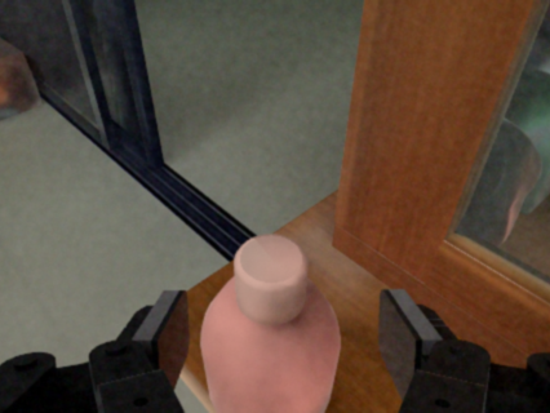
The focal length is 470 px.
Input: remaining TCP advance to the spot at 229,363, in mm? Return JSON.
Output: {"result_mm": 62}
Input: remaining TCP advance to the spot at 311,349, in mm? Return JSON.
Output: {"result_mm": 62}
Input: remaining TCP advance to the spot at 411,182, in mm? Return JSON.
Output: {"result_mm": 133}
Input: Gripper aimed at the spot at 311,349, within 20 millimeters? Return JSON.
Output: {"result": false}
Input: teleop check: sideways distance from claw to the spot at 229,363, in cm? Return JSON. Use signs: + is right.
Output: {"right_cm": -2.4}
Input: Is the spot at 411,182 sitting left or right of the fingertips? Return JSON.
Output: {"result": "right"}
